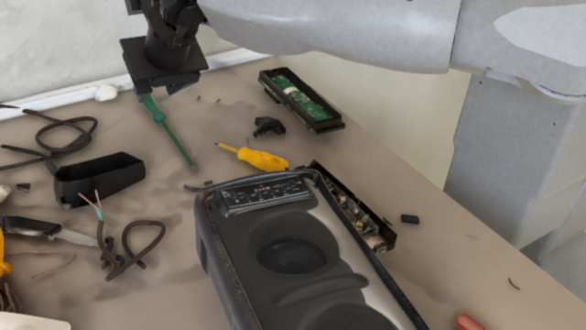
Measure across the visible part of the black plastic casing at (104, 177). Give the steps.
Physical span ≈ 11.9 cm
Edges: (54, 190), (145, 168)
Apparent span = sqrt((145 - 54)^2 + (190 - 168)^2) = 94 px
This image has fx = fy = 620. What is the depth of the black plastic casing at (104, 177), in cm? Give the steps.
Distance from the camera = focal length * physical span / apparent span = 620 * 11.9 / 94 = 78.5 cm
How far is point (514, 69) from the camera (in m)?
0.603
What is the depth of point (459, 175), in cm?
106.5
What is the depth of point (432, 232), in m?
0.799
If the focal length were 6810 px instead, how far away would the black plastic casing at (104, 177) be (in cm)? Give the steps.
Distance from the camera = focal length * physical span / apparent span = 6810 * 11.9 / 94 = 862.1 cm
